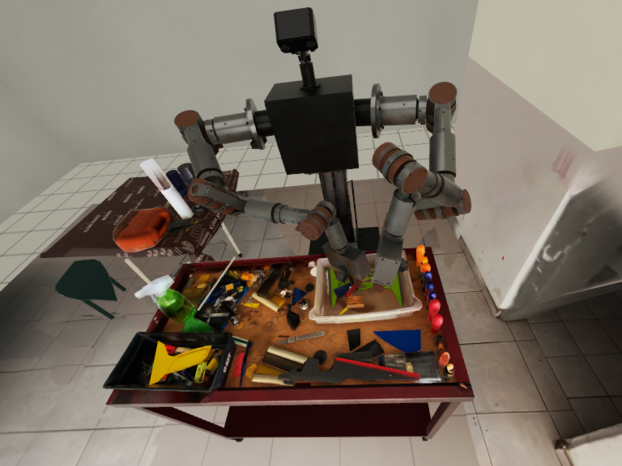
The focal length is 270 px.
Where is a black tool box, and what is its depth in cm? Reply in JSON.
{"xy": [137, 356], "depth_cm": 81.0}
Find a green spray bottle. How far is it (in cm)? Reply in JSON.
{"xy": [176, 313], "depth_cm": 88.5}
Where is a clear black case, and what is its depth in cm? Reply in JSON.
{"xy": [428, 369], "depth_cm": 72.2}
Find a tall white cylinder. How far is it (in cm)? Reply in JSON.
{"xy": [159, 180], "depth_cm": 134.1}
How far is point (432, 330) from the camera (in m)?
0.806
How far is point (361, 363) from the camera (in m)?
0.750
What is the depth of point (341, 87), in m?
0.861
